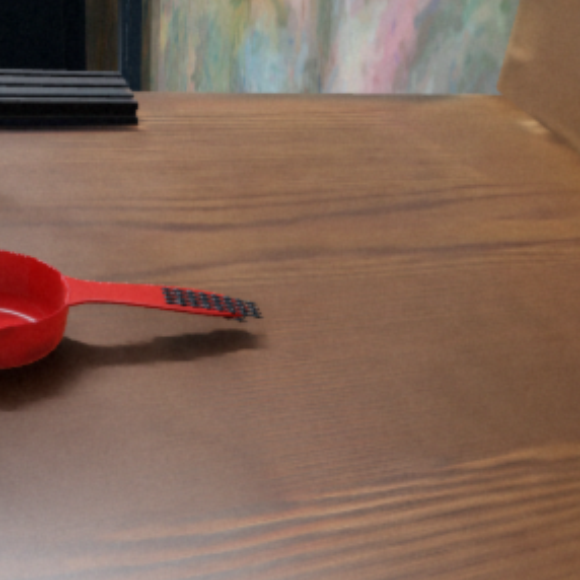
Along the viewing direction, how far away is the spot at pixel <495, 179> (centimeters)? Answer in JSON.
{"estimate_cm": 71.0}
Camera distance of the red measuring scoop @ <5, 329> (centimeters)? Answer in JSON.
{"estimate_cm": 42.6}
If I'm looking through this camera, how far away is the spot at pixel <122, 339> (centimeters)? Answer in JSON.
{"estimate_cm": 48.1}
need distance the red measuring scoop @ <5, 329> to the spot at pixel <495, 179>
Answer in centimeters. Answer in JSON.
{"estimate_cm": 41.0}
